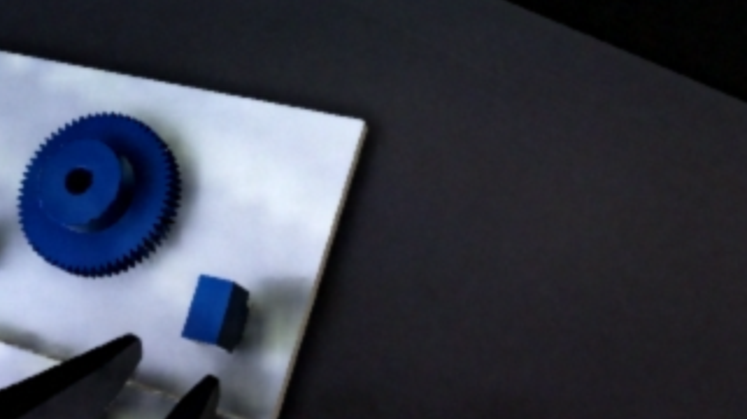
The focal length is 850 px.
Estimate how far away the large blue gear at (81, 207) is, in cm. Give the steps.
Physical size ≈ 6.3 cm
Opposite edges: (27, 243), (169, 149)
Size in the image = √((169 - 27)² + (243 - 149)²) = 170 px
Depth = focal length × physical size / size in the image = 850 × 6.3 / 170 = 31.5 cm
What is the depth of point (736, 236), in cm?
26.5
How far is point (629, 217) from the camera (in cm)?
27.5
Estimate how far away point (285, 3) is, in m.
0.332
